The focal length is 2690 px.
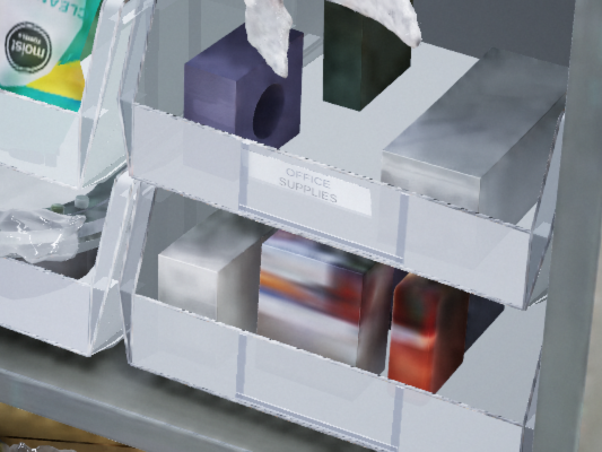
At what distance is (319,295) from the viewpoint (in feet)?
5.159

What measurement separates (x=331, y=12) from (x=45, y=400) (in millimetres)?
293

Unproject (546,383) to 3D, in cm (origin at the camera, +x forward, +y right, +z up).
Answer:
(144.3, 13.2, -8.5)

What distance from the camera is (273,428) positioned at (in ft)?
5.233

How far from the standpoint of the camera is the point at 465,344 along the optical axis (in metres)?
1.644

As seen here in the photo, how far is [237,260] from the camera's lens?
1610mm

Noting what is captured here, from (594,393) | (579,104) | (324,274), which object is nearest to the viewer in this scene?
(579,104)

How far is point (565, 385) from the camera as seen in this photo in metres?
1.438

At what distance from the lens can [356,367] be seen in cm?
153.7

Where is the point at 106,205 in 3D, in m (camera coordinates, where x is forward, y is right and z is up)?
(1.665, -0.120, 0.013)

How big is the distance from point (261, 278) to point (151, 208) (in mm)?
77

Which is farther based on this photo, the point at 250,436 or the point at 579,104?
the point at 250,436

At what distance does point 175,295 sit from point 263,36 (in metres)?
0.265

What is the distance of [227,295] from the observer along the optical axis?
161.1 centimetres

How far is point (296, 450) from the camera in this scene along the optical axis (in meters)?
1.577

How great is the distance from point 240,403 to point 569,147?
316 millimetres

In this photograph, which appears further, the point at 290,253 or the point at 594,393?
the point at 290,253

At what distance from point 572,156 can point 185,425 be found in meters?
0.341

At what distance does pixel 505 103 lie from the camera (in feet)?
5.092

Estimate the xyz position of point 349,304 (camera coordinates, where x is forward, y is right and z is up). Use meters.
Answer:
(1.564, 0.028, -0.046)

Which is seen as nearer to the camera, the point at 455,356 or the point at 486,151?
the point at 486,151

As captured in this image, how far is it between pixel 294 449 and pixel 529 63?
267 millimetres

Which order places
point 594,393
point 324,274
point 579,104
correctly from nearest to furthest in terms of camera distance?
point 579,104
point 594,393
point 324,274
